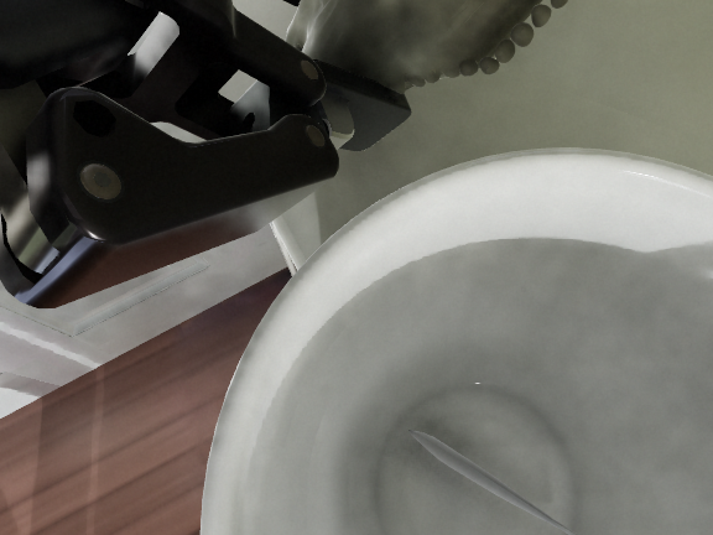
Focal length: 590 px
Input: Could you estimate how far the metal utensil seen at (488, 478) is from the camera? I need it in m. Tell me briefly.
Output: I'd say 0.124 m.
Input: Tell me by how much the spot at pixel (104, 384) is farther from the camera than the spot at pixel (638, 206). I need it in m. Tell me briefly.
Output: By about 0.948 m.
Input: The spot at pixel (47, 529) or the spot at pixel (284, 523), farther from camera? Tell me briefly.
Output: The spot at pixel (47, 529) is the farther one.
